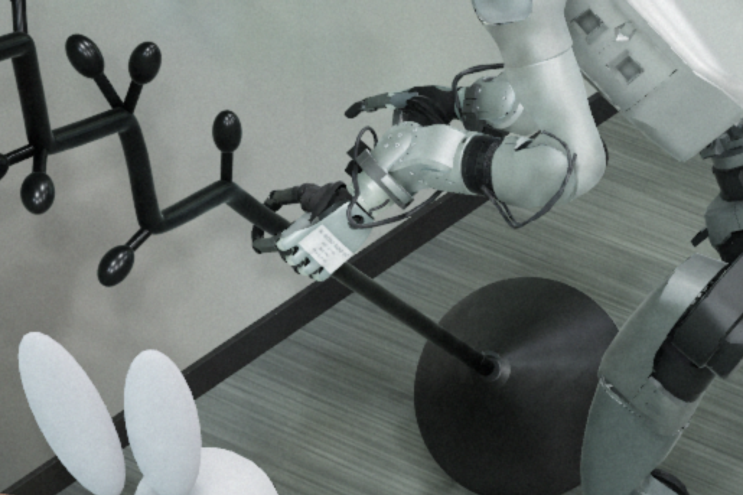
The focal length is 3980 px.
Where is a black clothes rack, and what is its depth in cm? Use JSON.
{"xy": [538, 383], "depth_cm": 464.8}
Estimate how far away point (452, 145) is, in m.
3.879
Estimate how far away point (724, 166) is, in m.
3.894
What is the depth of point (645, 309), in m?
3.878
